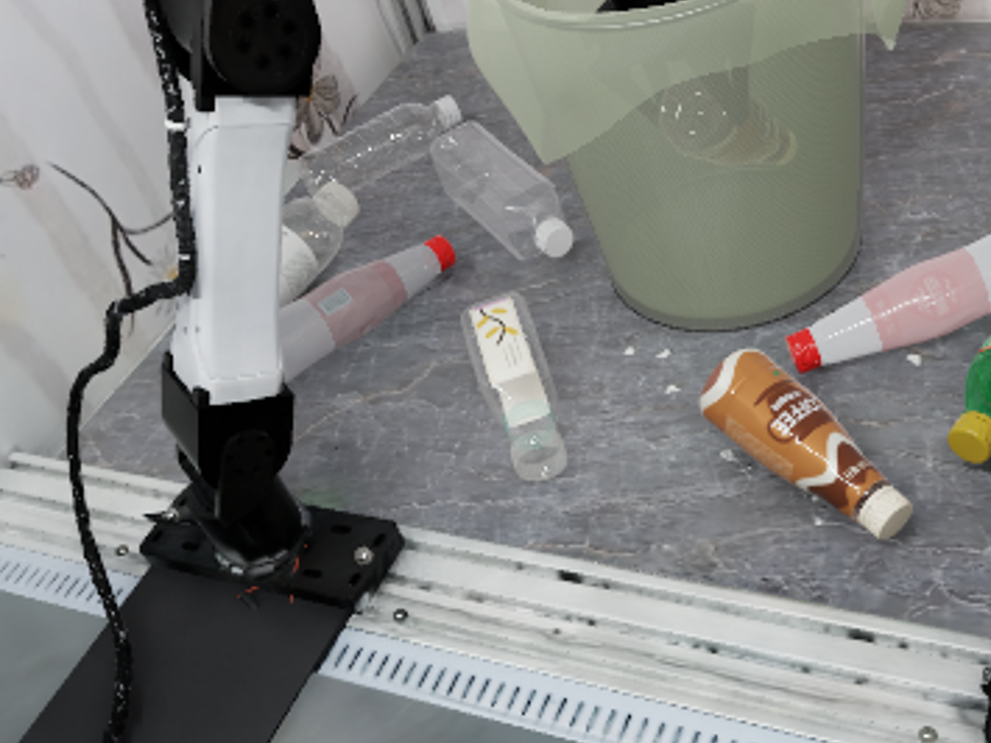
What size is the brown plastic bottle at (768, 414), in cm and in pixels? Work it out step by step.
Actual size ≈ 13.8 cm
Edge pixels: (715, 370), (867, 497)
Size in pixels = √((867 - 715)² + (497 - 370)²) = 198 px
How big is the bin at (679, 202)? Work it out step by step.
Actual size ≈ 21.0 cm
Edge pixels: (598, 243), (865, 159)
Size in pixels = √((865 - 598)² + (243 - 159)²) = 280 px
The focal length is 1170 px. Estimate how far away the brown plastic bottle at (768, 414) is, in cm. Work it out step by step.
Distance = focal length × actual size / size in pixels = 1170 × 13.8 / 198 = 81.5 cm
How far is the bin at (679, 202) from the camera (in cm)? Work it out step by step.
Distance = focal length × actual size / size in pixels = 1170 × 21.0 / 280 = 87.8 cm
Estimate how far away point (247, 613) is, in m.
0.824
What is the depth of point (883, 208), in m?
0.985
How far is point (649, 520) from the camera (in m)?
0.811
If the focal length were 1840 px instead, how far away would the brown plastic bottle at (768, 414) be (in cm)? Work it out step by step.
Distance = focal length × actual size / size in pixels = 1840 × 13.8 / 198 = 128.2 cm
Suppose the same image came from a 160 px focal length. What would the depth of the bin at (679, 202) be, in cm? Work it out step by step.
Distance = focal length × actual size / size in pixels = 160 × 21.0 / 280 = 12.0 cm
